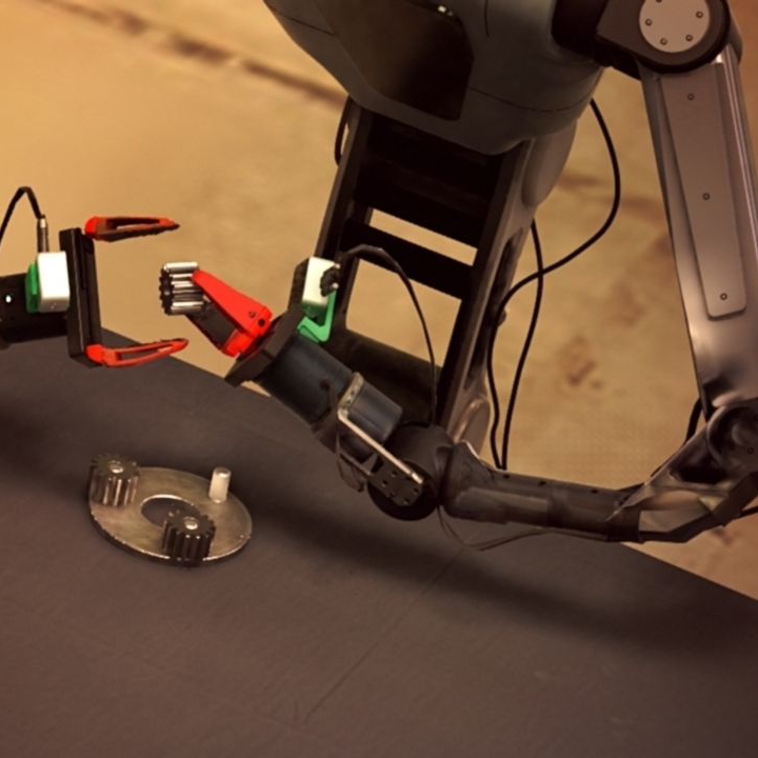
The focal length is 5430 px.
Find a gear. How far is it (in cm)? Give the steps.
Pixel: (173, 531)
Endpoints: (163, 530), (213, 541)
Size in the image = √((213 - 163)² + (541 - 530)²) = 51 px
Real size ≈ 4.2 cm
Distance from the camera = focal length · real size / size in the image = 5430 · 4.2 / 51 = 447.2 cm
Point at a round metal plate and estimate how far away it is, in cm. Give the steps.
Pixel: (127, 527)
Endpoints: (89, 517), (250, 517)
Size in the image = 250 - 89 = 161 px
Real size ≈ 13.9 cm
Distance from the camera = focal length · real size / size in the image = 5430 · 13.9 / 161 = 468.8 cm
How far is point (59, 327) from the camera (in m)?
4.445
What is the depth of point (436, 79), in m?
4.666
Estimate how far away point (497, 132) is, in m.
4.725
